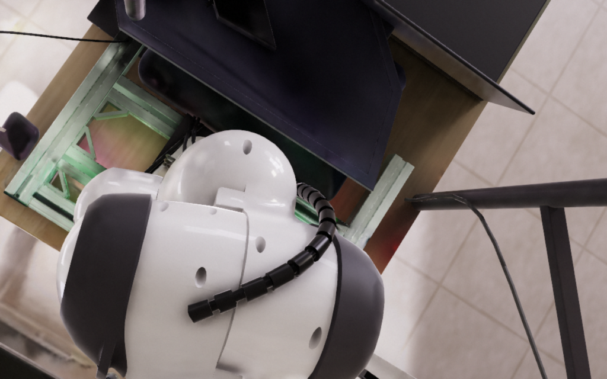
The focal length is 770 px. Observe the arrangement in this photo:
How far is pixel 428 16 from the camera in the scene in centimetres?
130.1

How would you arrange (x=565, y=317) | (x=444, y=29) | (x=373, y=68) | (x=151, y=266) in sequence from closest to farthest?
(x=151, y=266) → (x=565, y=317) → (x=373, y=68) → (x=444, y=29)

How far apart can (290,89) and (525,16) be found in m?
0.483

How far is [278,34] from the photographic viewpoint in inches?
44.00

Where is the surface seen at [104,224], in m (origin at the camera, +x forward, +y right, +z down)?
(0.472, -0.121, 0.022)

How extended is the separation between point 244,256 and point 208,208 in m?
0.049

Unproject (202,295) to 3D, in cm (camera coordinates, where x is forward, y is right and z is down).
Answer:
(47.0, -6.1, 6.5)

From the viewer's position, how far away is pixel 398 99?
1.151m

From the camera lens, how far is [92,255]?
46.3 centimetres

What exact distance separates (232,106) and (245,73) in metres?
0.071

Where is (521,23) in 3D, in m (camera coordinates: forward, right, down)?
(1.335, 0.376, -0.286)

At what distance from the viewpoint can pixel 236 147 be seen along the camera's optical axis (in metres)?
0.570

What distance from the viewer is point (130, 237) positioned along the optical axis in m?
0.468

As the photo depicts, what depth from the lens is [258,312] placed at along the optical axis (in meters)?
0.476

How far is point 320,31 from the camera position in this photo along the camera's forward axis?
3.714ft

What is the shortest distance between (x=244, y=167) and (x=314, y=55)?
0.597 m

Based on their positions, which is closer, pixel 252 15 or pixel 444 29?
pixel 252 15

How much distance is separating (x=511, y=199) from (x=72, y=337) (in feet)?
2.013

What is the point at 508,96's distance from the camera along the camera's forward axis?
1.067 m

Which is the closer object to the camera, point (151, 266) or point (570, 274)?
point (151, 266)

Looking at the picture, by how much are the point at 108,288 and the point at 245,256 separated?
0.085m

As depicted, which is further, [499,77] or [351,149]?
[499,77]

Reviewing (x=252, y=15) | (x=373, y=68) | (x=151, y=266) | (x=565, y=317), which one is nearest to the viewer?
(x=151, y=266)
